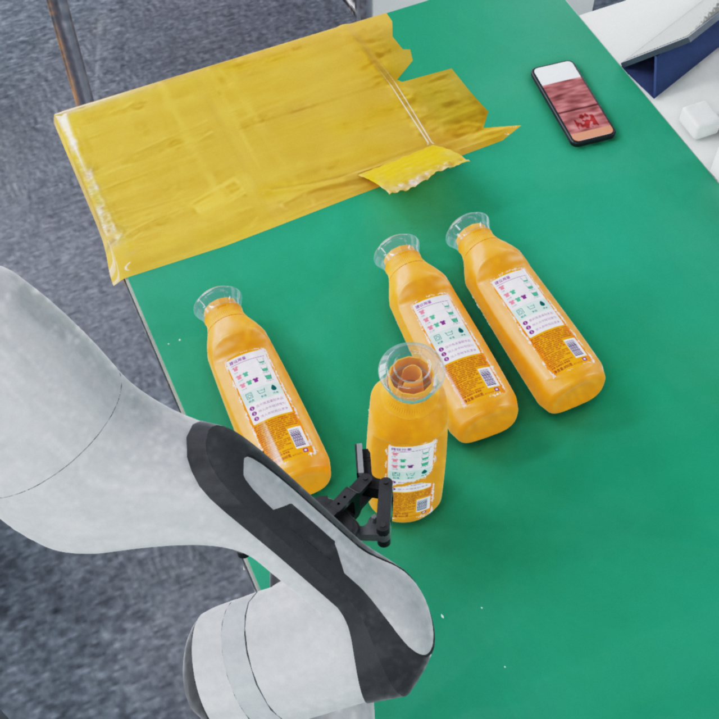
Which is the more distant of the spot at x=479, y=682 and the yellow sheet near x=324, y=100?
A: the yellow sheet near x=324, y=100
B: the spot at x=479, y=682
A
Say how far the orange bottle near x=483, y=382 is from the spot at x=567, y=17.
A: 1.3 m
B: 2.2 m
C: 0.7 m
C
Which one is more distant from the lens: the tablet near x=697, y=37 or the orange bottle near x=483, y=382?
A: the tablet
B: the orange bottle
A
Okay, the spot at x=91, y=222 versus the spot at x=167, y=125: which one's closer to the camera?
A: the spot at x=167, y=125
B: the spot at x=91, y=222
A
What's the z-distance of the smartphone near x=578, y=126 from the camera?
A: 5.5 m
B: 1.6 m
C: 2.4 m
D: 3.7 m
B
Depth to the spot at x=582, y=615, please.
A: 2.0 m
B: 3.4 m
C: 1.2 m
C
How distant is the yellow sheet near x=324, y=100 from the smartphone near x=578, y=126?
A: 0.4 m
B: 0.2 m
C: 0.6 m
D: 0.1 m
A
